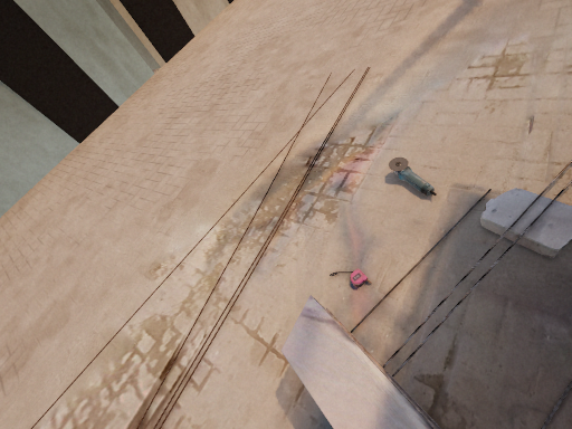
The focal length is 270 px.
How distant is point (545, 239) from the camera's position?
96.4 centimetres

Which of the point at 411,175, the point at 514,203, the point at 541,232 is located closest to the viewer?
the point at 541,232

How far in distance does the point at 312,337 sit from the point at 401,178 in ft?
3.16

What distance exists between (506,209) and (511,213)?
0.02 metres

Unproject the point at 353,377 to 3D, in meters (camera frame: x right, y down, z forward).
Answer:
(0.190, 0.458, 0.761)

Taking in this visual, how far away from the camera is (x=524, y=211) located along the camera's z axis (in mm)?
1034

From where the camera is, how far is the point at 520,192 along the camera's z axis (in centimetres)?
109.1

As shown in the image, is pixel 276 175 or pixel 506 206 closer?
pixel 506 206

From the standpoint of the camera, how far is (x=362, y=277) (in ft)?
3.94

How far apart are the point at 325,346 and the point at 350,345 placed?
77mm

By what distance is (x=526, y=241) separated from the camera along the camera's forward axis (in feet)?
3.31

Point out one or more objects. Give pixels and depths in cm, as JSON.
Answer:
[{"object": "pink tape measure", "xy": [355, 277], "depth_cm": 121.4}, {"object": "teal angle grinder", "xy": [420, 184], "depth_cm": 132.9}, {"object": "light grey block", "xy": [559, 230], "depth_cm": 96.3}]

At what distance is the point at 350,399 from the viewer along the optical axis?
73.4cm

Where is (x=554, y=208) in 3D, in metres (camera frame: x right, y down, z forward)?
(1.003, -0.023, 1.008)

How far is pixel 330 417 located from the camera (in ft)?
2.40

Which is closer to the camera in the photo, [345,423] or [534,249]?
[345,423]

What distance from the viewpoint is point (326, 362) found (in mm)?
812

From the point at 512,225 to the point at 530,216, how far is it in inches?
3.17
